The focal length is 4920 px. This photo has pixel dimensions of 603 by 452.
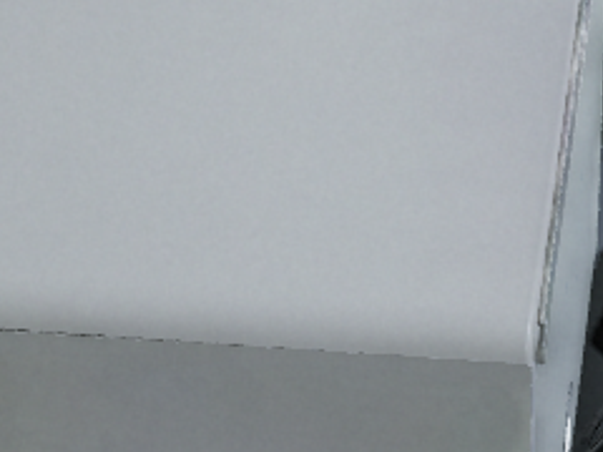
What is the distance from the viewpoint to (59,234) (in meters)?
0.92

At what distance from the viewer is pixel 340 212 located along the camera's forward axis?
36.17 inches

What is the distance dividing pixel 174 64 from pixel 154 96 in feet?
0.04

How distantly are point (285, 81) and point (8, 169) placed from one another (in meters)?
0.06

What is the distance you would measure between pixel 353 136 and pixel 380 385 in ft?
0.19

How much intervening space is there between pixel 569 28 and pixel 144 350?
118mm

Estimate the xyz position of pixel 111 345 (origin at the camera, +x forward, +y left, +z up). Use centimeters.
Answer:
(90.3, 3.5, -2.2)

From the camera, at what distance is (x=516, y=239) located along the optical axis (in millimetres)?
911

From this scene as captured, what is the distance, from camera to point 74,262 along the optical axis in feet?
2.98

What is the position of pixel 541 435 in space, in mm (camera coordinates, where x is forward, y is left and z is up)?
(928, -45, -39)

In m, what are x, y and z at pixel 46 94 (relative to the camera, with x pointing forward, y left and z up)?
(0.949, 0.049, 0.025)

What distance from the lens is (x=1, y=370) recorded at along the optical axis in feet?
2.99

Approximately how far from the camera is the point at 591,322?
132.8cm

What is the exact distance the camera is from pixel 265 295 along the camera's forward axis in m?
0.90

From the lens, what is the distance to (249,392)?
90.6 cm

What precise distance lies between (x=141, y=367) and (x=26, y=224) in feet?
0.12

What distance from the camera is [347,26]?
0.96 meters
